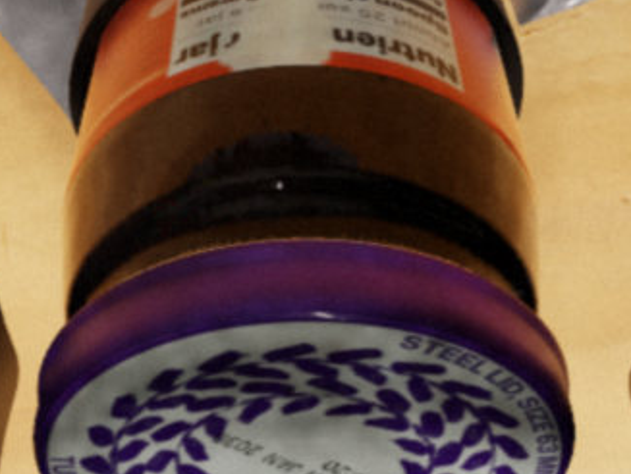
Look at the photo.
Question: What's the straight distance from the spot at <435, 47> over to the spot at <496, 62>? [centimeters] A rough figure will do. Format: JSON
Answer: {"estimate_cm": 2}

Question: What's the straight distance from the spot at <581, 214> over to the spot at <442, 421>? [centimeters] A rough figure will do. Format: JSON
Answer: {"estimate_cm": 19}

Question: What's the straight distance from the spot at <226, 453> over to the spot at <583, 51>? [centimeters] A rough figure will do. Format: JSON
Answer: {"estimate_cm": 16}

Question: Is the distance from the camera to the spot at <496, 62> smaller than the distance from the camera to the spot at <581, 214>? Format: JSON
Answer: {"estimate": true}

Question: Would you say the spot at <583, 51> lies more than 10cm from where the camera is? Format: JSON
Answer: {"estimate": true}

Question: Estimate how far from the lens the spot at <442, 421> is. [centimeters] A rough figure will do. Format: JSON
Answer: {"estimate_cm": 11}

